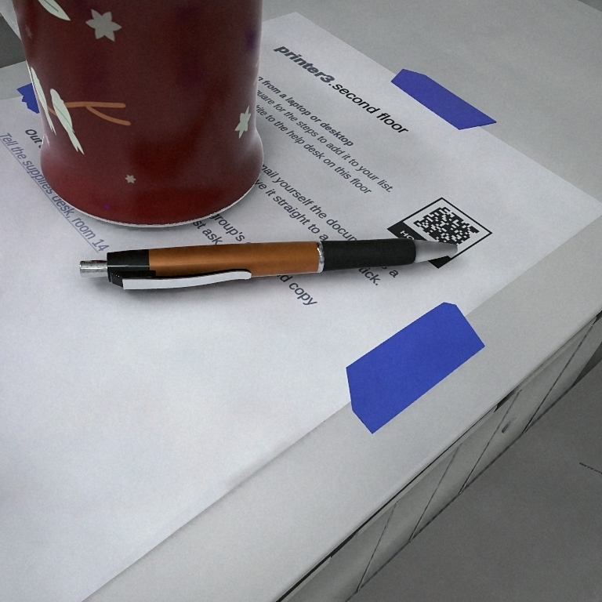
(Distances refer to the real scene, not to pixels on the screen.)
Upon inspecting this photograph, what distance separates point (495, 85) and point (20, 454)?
296mm

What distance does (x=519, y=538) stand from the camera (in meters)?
0.285

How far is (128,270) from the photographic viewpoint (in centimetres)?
23.2

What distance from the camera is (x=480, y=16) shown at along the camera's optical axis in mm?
414

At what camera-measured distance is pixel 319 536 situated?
18.8 cm

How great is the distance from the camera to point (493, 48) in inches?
15.26

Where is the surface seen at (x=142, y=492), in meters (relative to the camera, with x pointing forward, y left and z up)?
(0.191, 0.045, -0.054)

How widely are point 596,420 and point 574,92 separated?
174 millimetres

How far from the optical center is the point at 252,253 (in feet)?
0.789

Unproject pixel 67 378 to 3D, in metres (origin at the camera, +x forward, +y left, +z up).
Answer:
(0.214, 0.074, -0.025)

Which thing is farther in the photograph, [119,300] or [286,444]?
[119,300]

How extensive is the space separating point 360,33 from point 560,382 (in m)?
0.227

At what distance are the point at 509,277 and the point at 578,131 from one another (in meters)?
0.122

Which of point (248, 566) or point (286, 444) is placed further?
point (286, 444)

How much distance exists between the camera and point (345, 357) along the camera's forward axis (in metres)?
0.230

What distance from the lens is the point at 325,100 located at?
0.334m

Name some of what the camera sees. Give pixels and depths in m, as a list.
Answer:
- pen (235, 260): 0.239 m

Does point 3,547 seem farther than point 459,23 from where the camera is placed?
No
